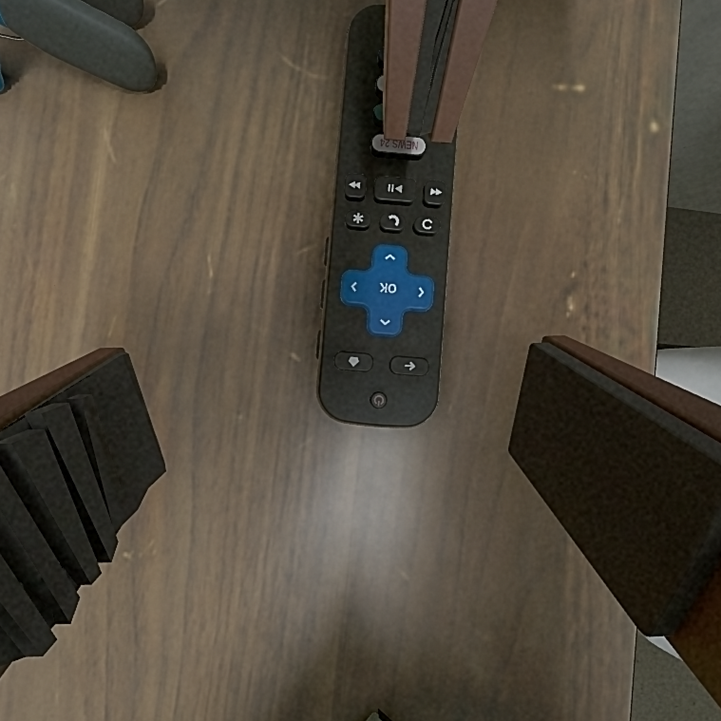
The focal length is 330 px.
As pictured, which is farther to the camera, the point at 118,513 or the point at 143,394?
the point at 143,394

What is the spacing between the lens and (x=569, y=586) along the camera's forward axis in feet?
0.407

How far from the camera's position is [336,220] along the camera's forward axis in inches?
4.24

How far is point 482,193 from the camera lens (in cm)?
12.9

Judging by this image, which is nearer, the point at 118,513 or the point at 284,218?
the point at 118,513

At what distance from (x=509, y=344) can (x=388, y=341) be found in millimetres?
51

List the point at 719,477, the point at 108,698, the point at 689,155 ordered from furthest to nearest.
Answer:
the point at 689,155 > the point at 108,698 > the point at 719,477

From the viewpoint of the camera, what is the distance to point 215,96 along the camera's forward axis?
0.414ft

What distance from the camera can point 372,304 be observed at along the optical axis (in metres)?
0.104

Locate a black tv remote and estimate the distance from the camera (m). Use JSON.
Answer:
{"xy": [378, 309], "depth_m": 0.104}

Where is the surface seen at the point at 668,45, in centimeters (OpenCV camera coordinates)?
(12.0, -12.4, 13.6)

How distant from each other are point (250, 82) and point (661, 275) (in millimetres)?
175

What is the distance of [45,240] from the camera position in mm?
121

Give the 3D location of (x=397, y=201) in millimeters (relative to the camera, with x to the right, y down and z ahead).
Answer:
(11, -51, 107)

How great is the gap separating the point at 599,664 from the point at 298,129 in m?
0.227

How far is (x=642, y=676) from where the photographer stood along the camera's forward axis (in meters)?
0.990

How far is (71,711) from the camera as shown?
0.373 feet

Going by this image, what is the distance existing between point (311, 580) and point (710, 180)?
4.496 feet
